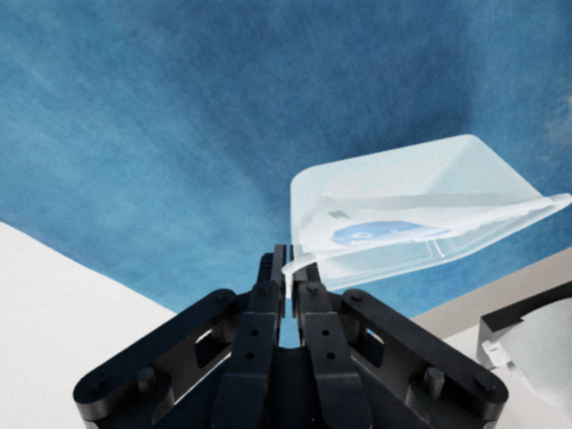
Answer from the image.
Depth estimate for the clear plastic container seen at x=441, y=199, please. 14.0 centimeters
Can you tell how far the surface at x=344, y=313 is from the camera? 11.9 centimeters
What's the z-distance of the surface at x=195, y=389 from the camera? 8.5 centimeters
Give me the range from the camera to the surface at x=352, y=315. 11.6 centimeters
